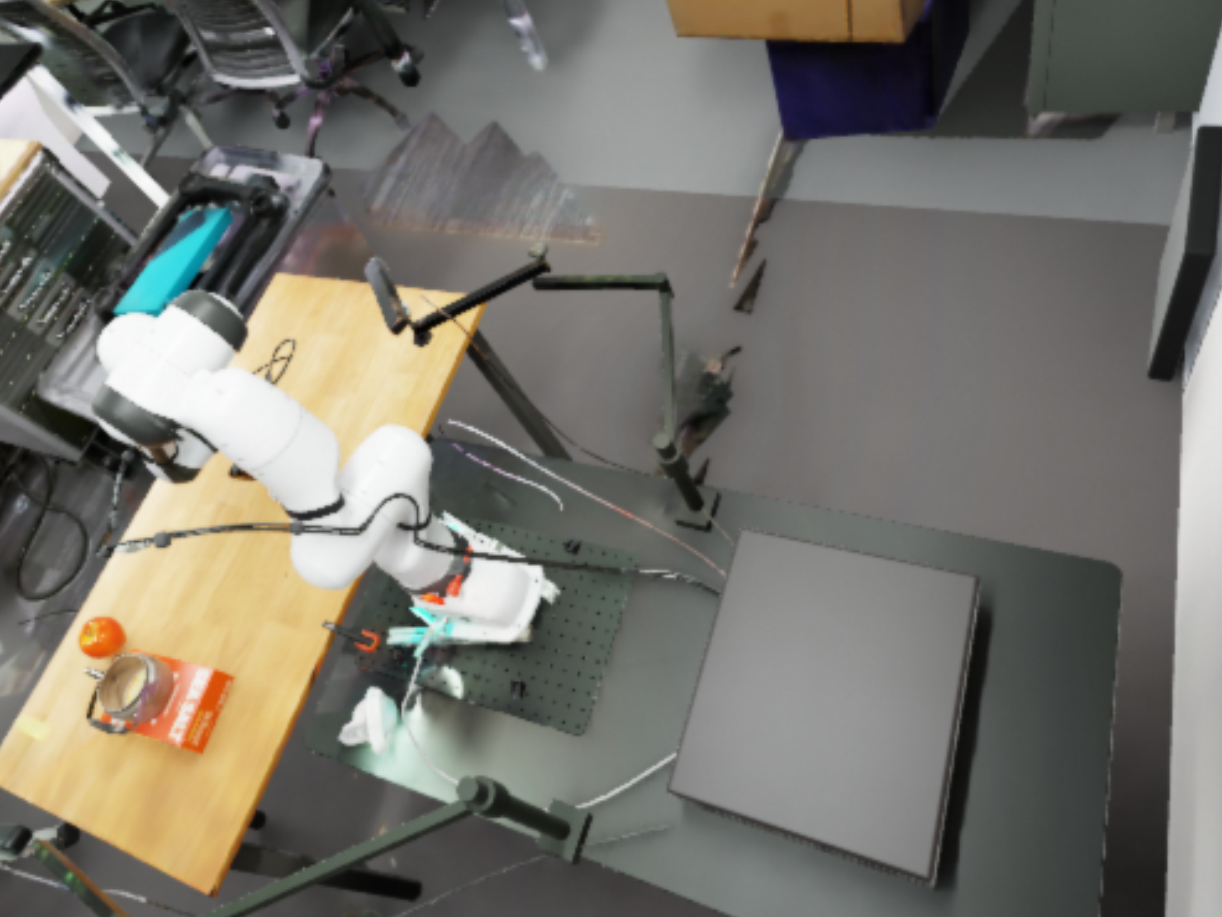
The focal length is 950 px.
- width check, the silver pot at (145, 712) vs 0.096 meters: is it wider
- Yes
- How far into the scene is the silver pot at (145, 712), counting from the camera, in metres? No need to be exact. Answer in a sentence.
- Seen from the camera, the silver pot at (145, 712) lies at a depth of 1.6 meters.
